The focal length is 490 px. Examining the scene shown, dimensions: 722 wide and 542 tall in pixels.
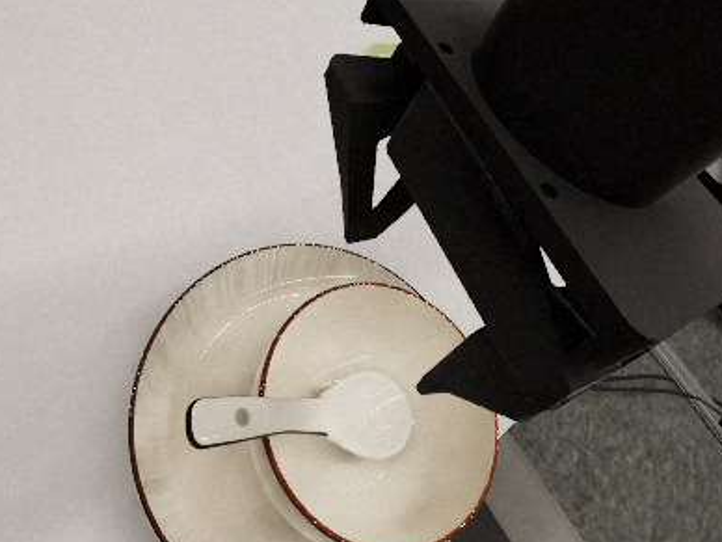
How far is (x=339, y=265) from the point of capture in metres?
0.311

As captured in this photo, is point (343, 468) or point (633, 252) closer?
point (633, 252)

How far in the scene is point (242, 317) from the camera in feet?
0.932

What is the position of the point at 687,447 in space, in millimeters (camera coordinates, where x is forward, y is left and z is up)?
(1247, -838, -443)

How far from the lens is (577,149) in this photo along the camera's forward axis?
85mm

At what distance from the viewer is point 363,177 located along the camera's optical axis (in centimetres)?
15.7

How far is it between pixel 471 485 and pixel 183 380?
145 mm

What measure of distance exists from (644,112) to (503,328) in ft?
0.158

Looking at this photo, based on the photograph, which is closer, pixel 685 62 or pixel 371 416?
pixel 685 62

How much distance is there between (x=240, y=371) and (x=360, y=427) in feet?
0.224

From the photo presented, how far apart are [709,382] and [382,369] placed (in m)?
1.555

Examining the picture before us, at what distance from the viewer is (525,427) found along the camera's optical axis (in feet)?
3.578

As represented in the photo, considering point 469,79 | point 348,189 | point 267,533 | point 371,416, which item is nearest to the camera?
point 469,79

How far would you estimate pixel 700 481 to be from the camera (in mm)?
1206

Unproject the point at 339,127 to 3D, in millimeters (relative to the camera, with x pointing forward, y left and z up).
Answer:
(140, 6, 43)

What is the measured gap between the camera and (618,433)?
1.184m

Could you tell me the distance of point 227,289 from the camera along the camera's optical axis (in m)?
0.278
